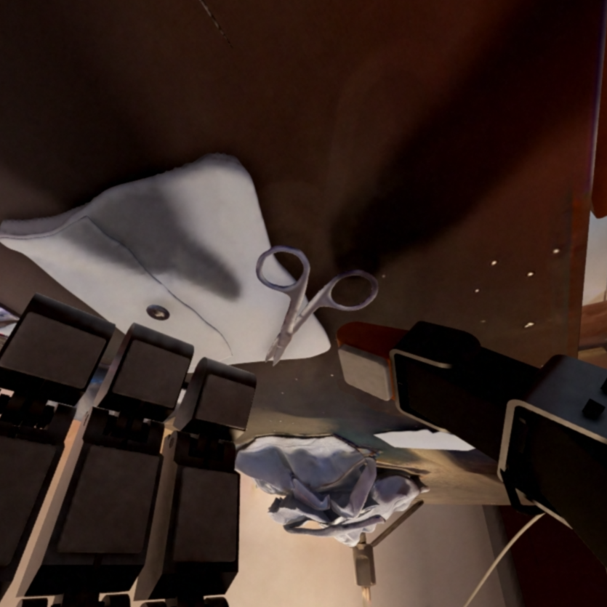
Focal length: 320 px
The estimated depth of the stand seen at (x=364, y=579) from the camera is 489 mm.
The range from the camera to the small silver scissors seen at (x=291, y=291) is 159 mm.
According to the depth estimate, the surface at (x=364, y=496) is 360 mm from the camera.
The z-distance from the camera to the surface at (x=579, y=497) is 85 mm.
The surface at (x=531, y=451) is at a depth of 99 mm.
